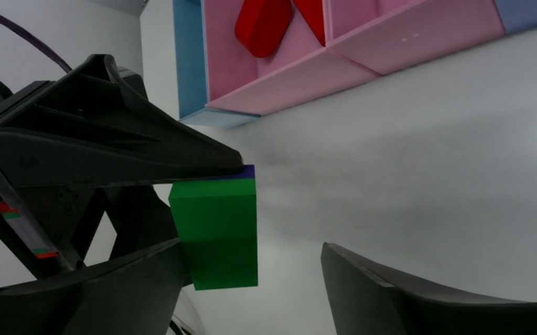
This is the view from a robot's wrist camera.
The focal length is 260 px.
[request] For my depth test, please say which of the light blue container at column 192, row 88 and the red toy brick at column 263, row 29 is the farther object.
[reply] the light blue container
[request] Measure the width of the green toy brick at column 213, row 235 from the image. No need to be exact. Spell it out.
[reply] three centimetres
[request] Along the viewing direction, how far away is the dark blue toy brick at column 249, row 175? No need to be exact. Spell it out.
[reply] ten centimetres
